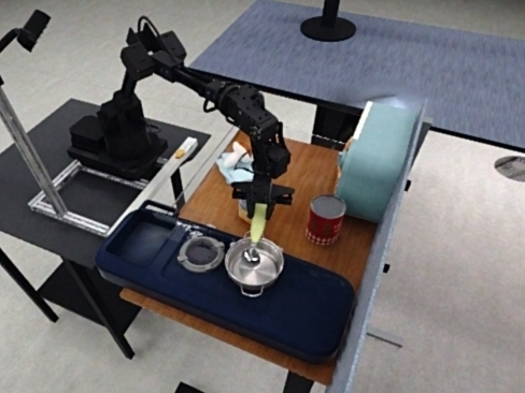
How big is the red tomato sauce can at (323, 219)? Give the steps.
True size ≈ 10.3 cm
Edges: (316, 243), (332, 194)
Size in pixels = sqrt((332 - 316)^2 + (243 - 194)^2) = 52 px
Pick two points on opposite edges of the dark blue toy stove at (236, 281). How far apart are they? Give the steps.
True size ≈ 47.5 cm
Edges: (113, 230), (346, 326)
Size in pixels = sqrt((346 - 113)^2 + (326 - 230)^2) = 252 px
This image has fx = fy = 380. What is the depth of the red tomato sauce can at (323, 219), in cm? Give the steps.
Depth = focal length * true size / size in pixels = 380 * 10.3 / 52 = 75.3 cm
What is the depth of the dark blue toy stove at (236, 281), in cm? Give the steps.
Depth = focal length * true size / size in pixels = 380 * 47.5 / 252 = 71.6 cm
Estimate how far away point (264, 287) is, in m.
0.640
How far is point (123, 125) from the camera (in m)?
0.879
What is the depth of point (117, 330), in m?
1.197
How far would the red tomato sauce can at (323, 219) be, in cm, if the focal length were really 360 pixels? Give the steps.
Depth = focal length * true size / size in pixels = 360 * 10.3 / 52 = 71.3 cm
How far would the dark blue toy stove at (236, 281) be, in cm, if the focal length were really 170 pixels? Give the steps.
Depth = focal length * true size / size in pixels = 170 * 47.5 / 252 = 32.0 cm
